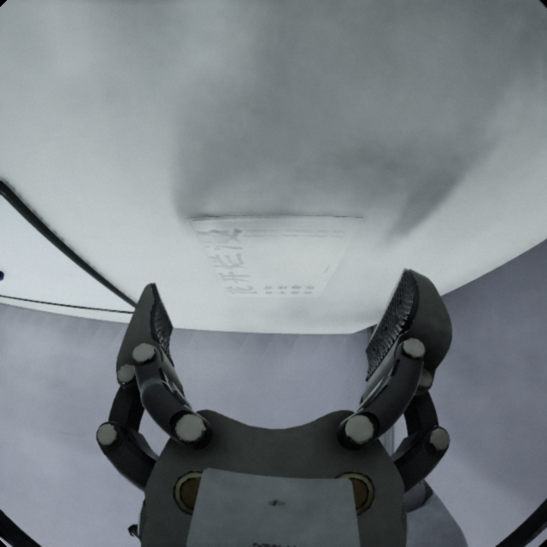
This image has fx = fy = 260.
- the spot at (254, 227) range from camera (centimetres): 14
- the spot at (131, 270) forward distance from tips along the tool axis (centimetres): 5
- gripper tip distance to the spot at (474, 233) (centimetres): 14
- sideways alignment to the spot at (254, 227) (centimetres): left by 1
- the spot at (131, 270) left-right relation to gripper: left
